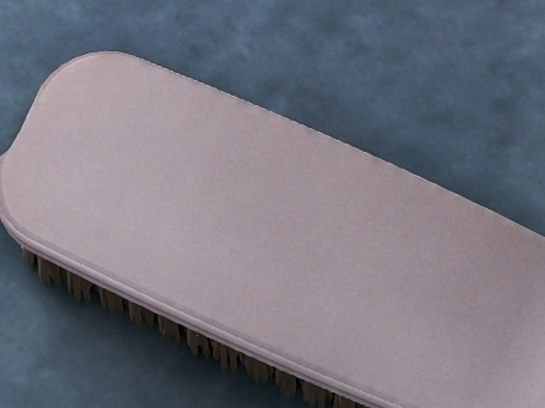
Which lies at the greater depth: the pale pink brush at <387, 261> or the spot at pixel <55, 7>? Return JSON. -> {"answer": "spot at pixel <55, 7>"}
Range to the spot at pixel <503, 247>, in cm? Return JSON. -> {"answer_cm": 34.6}
Estimate, in the real 3D scene, the distance from the pale pink brush at <387, 261> to the spot at pixel <301, 352>. Report lengths in cm. Return JSON. -> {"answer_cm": 2.1}
Distance, the spot at pixel <503, 247> to the spot at pixel <141, 171>, in cm? Return JSON. -> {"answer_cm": 6.0}
Which is the more faraway one, the spot at pixel <308, 20> or the spot at pixel <301, 352>? Return JSON. -> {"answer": "spot at pixel <308, 20>"}
What is the distance between the spot at pixel <26, 256> and the spot at pixel <308, 20>, measured point to point, in cm? Return JSON. -> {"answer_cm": 6.8}
How far is it from the spot at pixel <241, 294> over to the spot at pixel <55, 7>, in cm? Return JSON. -> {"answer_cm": 8.4}
